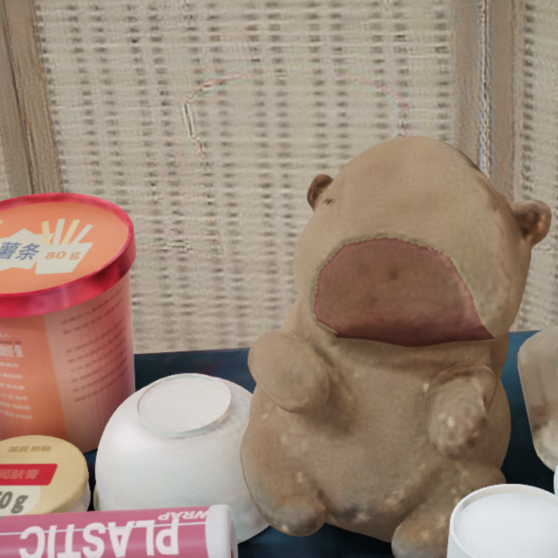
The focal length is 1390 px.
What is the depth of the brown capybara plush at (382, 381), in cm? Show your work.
Physical span ~ 19.5 cm
Edge pixels: (357, 532), (425, 137)
Span in the image = sqrt((425 - 357)**2 + (532 - 137)**2) = 401 px
Distance from the camera = focal length * physical span / span in the image = 1390 * 19.5 / 401 = 67.6 cm
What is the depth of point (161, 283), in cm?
154.4
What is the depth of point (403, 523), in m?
0.68
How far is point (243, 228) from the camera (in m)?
1.49
